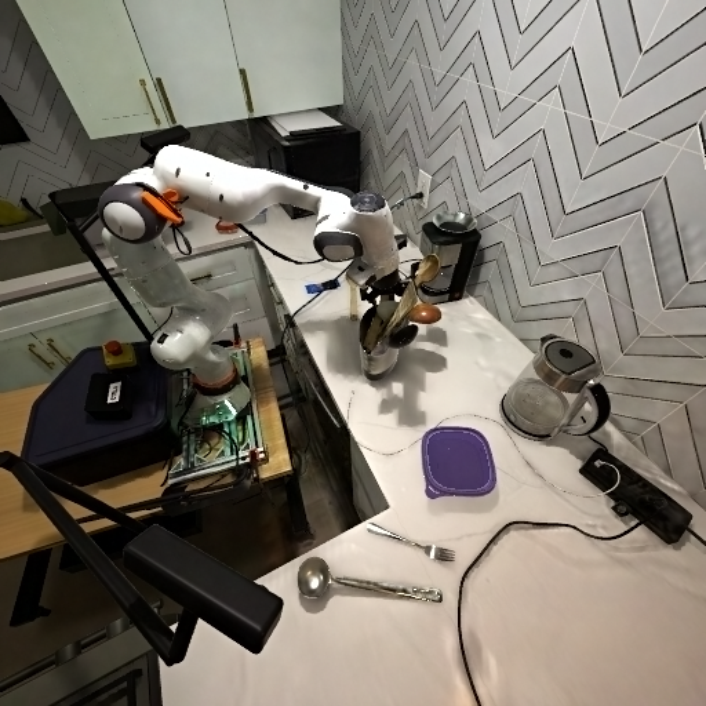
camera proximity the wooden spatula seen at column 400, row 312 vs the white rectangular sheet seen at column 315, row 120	the wooden spatula
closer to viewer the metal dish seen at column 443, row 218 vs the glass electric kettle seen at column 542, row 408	the glass electric kettle
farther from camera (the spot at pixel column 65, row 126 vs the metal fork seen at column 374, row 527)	the spot at pixel column 65, row 126
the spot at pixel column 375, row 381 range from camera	1.01 metres
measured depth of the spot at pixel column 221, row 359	0.96 metres
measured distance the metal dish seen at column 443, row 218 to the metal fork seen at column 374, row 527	0.94 metres
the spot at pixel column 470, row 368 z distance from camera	1.03 metres
